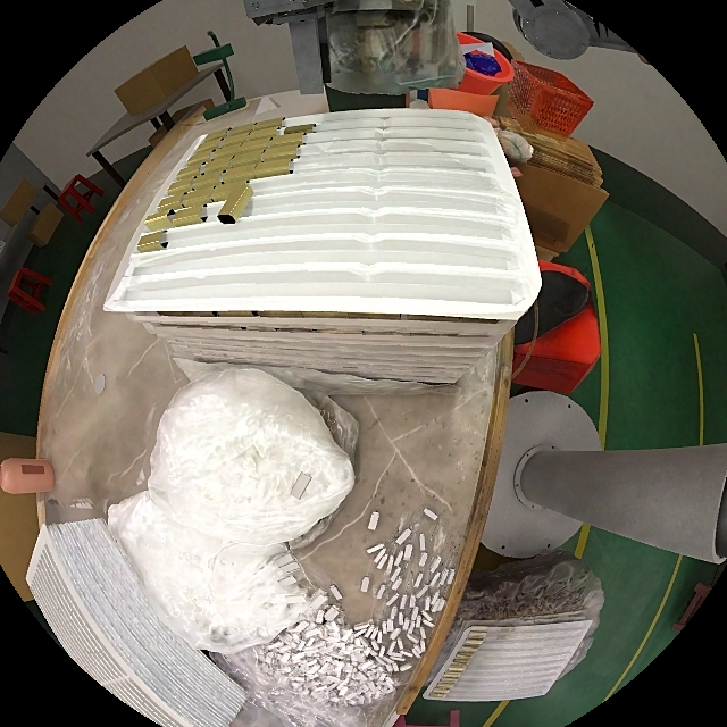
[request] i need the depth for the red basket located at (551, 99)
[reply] Along the camera's viewing axis, the red basket located at (551, 99) is 395 mm out.
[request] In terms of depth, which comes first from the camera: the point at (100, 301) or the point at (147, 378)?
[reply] Comparing the point at (100, 301) and the point at (147, 378), the smaller distance from the camera belongs to the point at (147, 378).
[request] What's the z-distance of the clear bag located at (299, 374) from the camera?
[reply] The distance between the lens and the clear bag located at (299, 374) is 385 mm.
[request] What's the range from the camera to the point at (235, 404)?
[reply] Along the camera's viewing axis, the point at (235, 404) is 312 mm out.
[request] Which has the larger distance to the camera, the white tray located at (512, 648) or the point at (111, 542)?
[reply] In terms of distance to the camera, between the white tray located at (512, 648) and the point at (111, 542) the larger belongs to the white tray located at (512, 648).
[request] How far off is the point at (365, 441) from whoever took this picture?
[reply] In camera coordinates, the point at (365, 441) has a depth of 399 mm.
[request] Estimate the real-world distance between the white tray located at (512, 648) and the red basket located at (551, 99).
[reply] distance from the white tray located at (512, 648) to the red basket located at (551, 99) is roughly 1399 mm
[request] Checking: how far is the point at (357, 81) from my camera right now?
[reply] The range from the camera to the point at (357, 81) is 246 mm.
